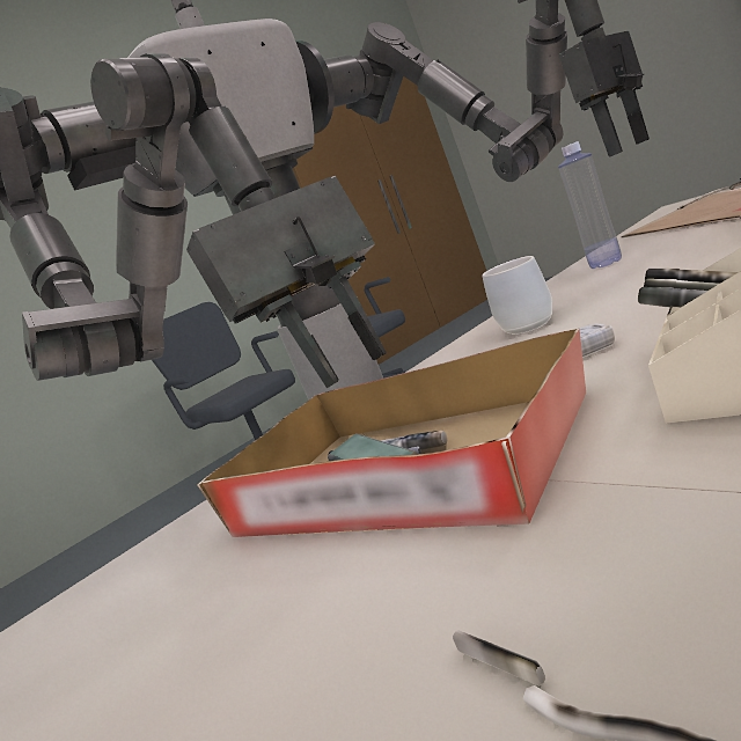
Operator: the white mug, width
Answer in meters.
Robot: 0.090 m
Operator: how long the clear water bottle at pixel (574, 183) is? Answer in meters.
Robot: 0.221 m
